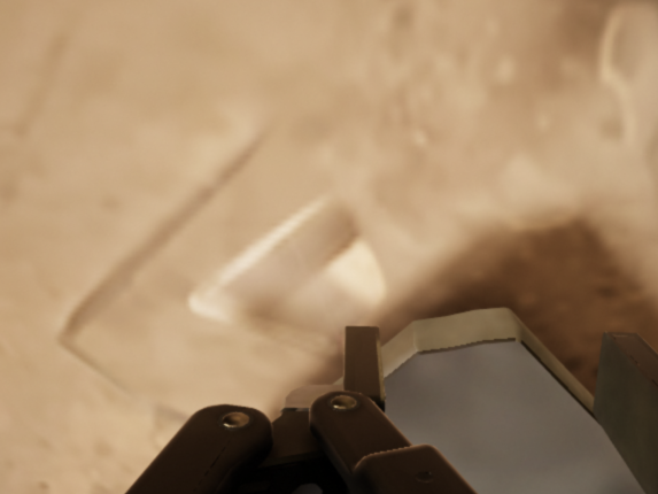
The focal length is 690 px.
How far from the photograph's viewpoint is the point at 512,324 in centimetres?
20.6

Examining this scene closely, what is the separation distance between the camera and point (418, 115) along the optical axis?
0.21 metres

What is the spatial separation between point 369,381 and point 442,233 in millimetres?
105

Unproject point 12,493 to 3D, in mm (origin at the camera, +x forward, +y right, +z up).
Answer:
(294, -136, -106)

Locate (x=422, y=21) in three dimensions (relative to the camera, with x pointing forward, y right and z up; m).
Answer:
(0.199, 0.027, 0.065)

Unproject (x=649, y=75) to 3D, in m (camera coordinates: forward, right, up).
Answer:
(0.203, 0.095, 0.051)

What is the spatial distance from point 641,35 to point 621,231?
63 millimetres

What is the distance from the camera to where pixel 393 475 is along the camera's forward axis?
9.3 centimetres

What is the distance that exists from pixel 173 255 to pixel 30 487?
136mm

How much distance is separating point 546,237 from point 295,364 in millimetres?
101

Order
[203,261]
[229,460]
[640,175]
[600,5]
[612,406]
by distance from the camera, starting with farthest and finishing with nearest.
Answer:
[203,261] > [640,175] > [600,5] > [612,406] > [229,460]

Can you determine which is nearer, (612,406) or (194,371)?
(612,406)

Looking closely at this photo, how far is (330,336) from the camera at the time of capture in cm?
25.0

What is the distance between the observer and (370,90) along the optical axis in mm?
208

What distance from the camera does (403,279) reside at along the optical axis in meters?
0.24

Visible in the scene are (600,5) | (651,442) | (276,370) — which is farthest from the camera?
(276,370)

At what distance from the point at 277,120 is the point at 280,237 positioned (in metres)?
0.04

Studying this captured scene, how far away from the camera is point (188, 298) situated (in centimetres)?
24.5

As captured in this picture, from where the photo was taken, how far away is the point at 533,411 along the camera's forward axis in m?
0.21

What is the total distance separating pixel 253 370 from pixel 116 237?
7.1cm

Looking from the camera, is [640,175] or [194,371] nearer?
[640,175]

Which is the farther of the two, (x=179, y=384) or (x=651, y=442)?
(x=179, y=384)

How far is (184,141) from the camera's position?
0.22m
